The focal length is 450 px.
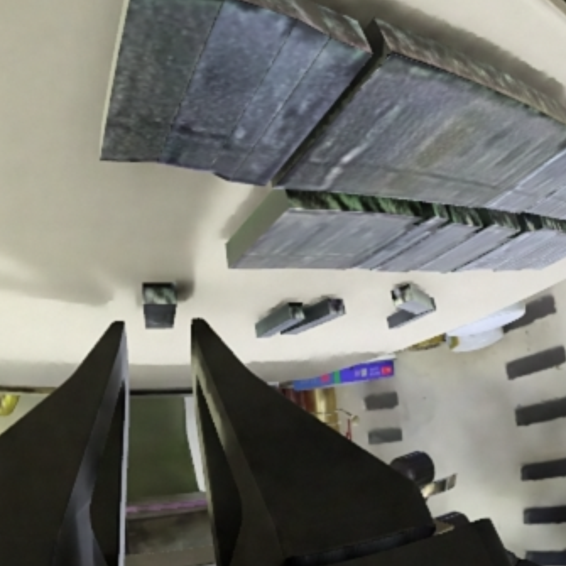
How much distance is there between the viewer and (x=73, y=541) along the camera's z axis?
0.145 feet

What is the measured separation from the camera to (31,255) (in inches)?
3.08

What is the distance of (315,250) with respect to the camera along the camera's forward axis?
8.0 centimetres

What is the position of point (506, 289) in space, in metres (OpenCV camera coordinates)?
(0.096, 0.005, 0.178)

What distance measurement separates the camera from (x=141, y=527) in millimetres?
225

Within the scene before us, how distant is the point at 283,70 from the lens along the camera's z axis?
3.7 cm

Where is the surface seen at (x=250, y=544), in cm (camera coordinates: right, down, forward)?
(-0.3, 3.7, 5.6)

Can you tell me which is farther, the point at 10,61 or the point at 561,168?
the point at 561,168

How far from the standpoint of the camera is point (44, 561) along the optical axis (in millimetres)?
35

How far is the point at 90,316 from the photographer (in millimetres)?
123

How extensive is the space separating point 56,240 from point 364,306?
0.355 feet

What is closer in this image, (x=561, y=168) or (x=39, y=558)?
(x=39, y=558)

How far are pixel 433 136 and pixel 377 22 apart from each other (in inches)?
0.68

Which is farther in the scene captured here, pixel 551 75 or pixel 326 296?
pixel 326 296

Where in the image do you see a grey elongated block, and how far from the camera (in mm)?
(431, 222), 77 mm

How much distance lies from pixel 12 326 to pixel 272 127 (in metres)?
0.12

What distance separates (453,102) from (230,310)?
99mm

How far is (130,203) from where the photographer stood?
66 millimetres

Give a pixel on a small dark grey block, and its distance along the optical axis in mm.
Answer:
(159, 303), 98 mm
